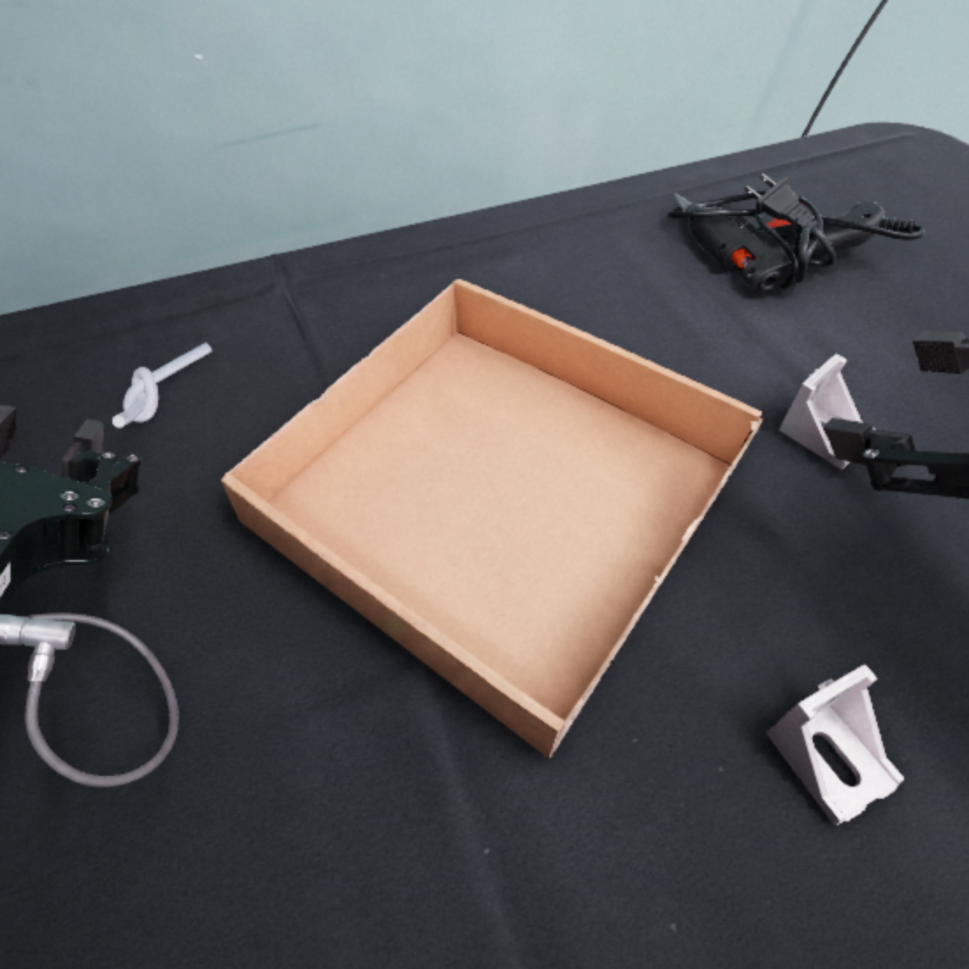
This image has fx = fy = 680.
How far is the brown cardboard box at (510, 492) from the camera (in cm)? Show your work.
Physical span ≈ 20.7 cm
Edges: (335, 381), (658, 586)
Span in the image = sqrt((658 - 335)^2 + (586 - 381)^2) = 383 px
Distance = focal length * physical span / span in the image = 680 * 20.7 / 383 = 36.8 cm
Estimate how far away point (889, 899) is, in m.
0.254
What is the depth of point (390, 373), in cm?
41.9
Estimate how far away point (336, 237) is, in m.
0.872
